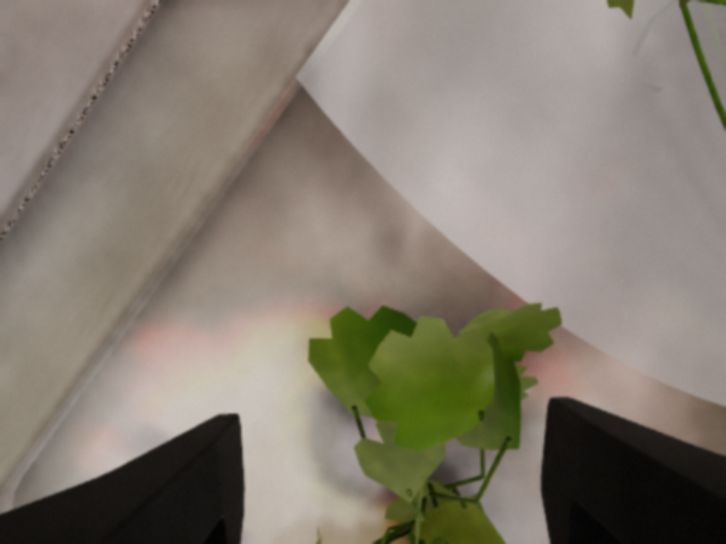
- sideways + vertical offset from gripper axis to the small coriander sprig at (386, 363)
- Left: 0 mm, up: 2 mm.
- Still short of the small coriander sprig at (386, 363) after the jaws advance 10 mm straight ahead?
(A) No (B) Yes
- B
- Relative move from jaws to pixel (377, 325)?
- Left: 2 mm, up: 6 mm, forward: 26 mm.
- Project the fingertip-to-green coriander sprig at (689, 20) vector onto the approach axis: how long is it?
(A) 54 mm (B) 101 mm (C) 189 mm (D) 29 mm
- D
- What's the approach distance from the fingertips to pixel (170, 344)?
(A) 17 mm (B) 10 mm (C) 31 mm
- C
